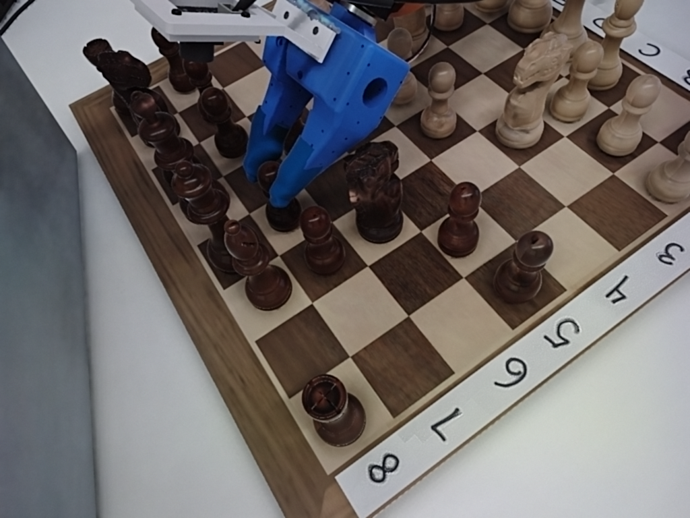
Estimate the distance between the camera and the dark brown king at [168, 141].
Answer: 26.0 centimeters
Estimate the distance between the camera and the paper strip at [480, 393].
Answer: 24.4 centimeters
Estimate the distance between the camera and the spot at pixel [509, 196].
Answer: 30.0 centimeters
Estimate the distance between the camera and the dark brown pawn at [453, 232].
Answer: 26.9 centimeters
